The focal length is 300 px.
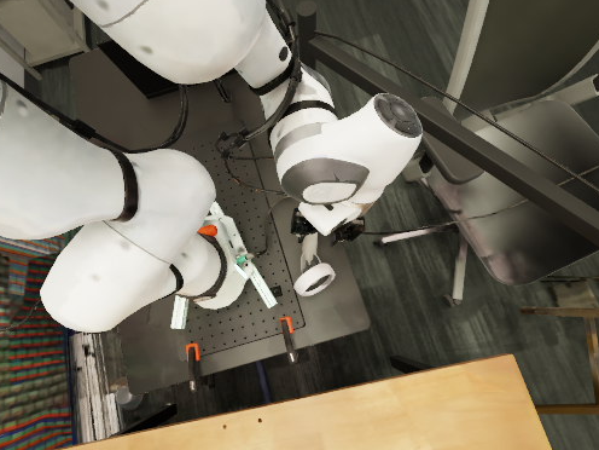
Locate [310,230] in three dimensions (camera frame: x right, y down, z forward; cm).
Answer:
(1.7, 1.2, 59.7)

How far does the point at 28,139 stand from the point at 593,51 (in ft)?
4.13

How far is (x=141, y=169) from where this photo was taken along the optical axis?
315 millimetres

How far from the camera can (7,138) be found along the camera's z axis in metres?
0.20

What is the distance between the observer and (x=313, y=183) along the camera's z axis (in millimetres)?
368

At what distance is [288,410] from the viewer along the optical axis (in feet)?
2.10

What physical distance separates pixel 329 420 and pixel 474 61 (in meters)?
0.86

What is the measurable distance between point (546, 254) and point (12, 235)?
112.6cm

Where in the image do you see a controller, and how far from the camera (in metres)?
[310,270], 0.654 metres

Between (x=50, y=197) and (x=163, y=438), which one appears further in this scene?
(x=163, y=438)

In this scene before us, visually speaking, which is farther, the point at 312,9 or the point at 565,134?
the point at 565,134

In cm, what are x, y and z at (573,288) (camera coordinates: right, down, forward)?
(116.9, 28.1, 140.4)

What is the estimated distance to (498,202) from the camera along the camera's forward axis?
0.95 metres

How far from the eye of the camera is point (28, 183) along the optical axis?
214 mm

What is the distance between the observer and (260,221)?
772 mm

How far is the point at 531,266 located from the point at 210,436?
93.4 cm

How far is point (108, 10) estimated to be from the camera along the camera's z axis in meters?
0.17

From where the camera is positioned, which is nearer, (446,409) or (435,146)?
(446,409)
